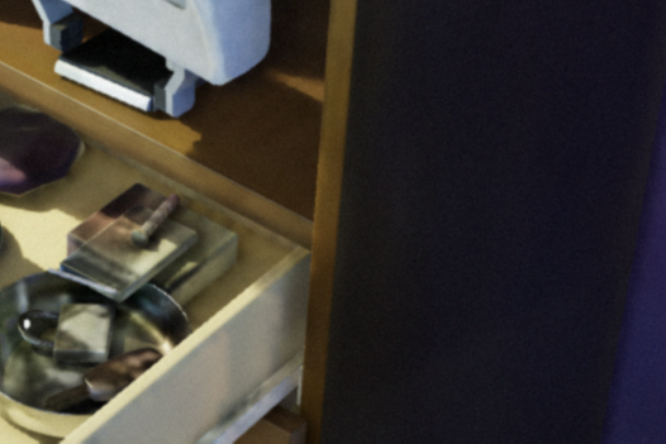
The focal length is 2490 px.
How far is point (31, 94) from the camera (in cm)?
144.9
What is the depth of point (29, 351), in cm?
143.1
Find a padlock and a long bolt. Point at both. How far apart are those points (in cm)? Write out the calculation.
Padlock: at (74, 342), depth ≈ 142.6 cm
Long bolt: at (142, 233), depth ≈ 145.8 cm
Gap in the image plane ≈ 7.2 cm
Depth gap = 145.8 - 142.6 = 3.2 cm
Straight-line distance = √(gap in the image plane² + depth gap²) = √(7.2² + 3.2²) = 7.9 cm
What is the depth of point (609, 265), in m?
1.711
